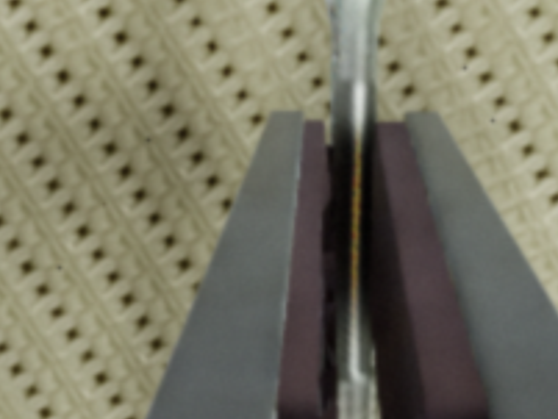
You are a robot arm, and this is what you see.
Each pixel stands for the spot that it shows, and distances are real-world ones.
how far between the point at 126,104 and the point at 556,134 around 0.060 m
Give me the range from the camera to the point at 556,134. around 0.128 m
Let me know the depth of the point at 51,29. around 0.130 m
From the camera's point of view, is the point at 220,378 more than 0.03 m away? yes
From this vantage point, how far off is the point at 195,48? around 0.129 m
Give me the depth of the point at 126,104. around 0.131 m
Give the depth of the point at 45,237 relative to the camera. around 0.133 m
What's the range from the camera to the point at 523,67? around 0.128 m
